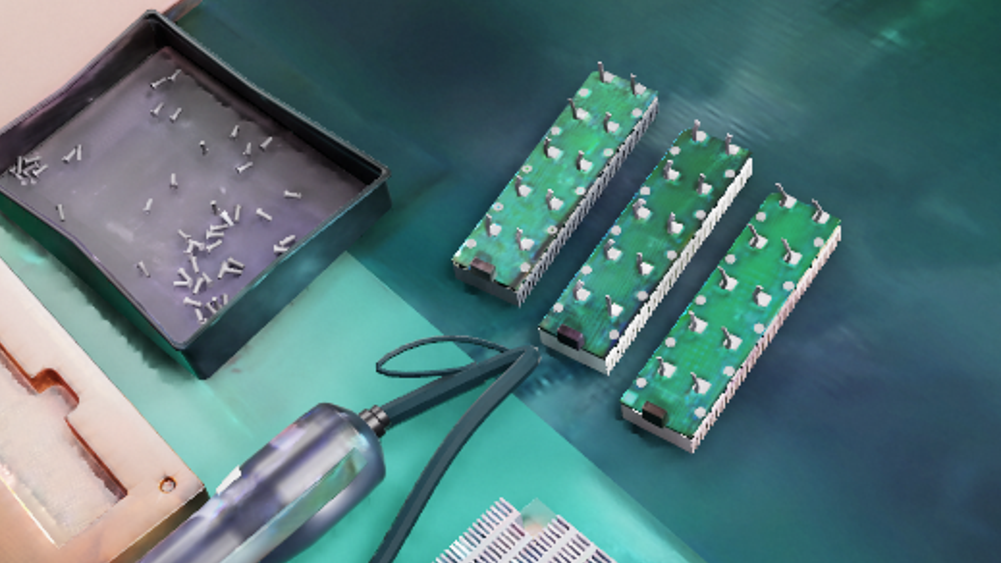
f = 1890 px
Ignore everything else; how wide is the green circuit board @ (566, 178)? Give it in m. Roughly is fine. Just the number. Answer: 0.05
distance the green circuit board @ (566, 178) and the black screwdriver cable @ (423, 400)
Give it in m. Roughly is fine. Just the number. Answer: 0.18
Out of the dark screw tray @ (141, 160) and the black screwdriver cable @ (423, 400), which one is the farther away? Answer: dark screw tray
From where this photo was taken, how far away is the green circuit board @ (566, 178)? Give it in m. Roughly is fine. Just the number. Answer: 1.12
